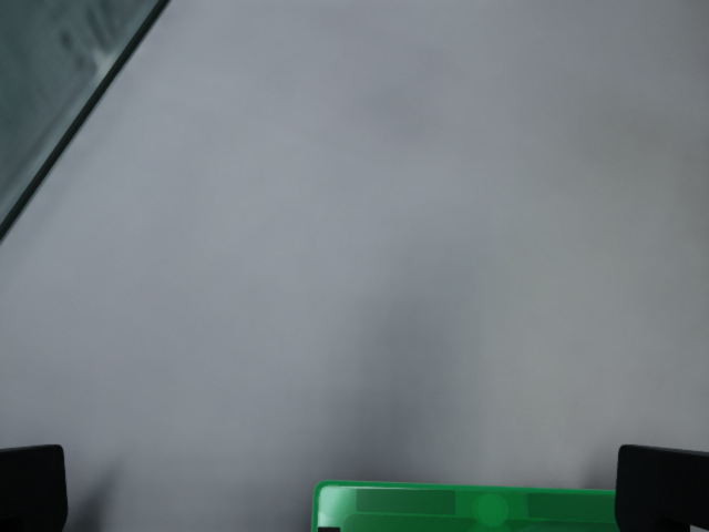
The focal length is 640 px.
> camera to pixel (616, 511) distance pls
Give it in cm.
11.6 centimetres
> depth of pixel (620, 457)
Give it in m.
0.114 metres
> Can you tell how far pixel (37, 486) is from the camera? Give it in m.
0.105 metres
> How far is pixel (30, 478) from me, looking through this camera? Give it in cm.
10.3 centimetres
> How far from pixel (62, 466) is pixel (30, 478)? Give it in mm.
11 millimetres
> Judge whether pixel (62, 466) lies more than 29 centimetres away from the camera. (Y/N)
N
